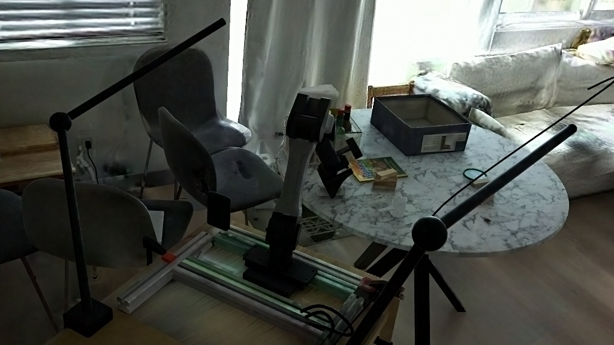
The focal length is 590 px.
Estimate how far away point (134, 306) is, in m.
1.429
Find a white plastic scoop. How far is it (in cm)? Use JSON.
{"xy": [399, 208], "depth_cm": 183.3}
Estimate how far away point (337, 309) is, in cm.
150.3
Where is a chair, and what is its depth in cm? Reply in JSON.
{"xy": [231, 165], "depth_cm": 263.8}
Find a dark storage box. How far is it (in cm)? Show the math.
Pixel: (402, 118)
Endpoints: (374, 127), (470, 121)
Size in pixels = sqrt((470 - 374)^2 + (127 - 121)^2) = 96 px
Actual size ≈ 37.6 cm
Distance = focal length * actual size / size in pixels = 590 * 37.6 / 96 = 231.1 cm
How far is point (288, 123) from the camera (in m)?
1.518
